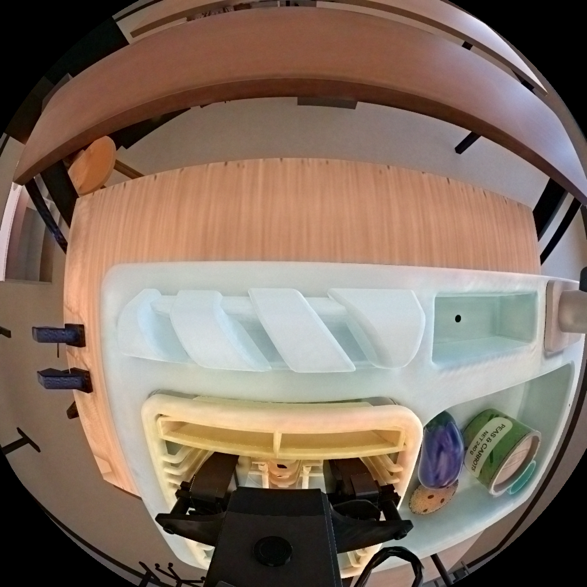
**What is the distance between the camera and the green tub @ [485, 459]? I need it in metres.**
0.098 m.

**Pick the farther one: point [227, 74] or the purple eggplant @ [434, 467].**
The purple eggplant @ [434, 467].

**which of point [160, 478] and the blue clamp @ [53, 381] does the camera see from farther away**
The blue clamp @ [53, 381].

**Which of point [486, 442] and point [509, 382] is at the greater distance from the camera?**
Point [486, 442].

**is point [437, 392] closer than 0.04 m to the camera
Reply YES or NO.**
NO.

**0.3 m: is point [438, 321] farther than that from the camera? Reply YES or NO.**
NO.

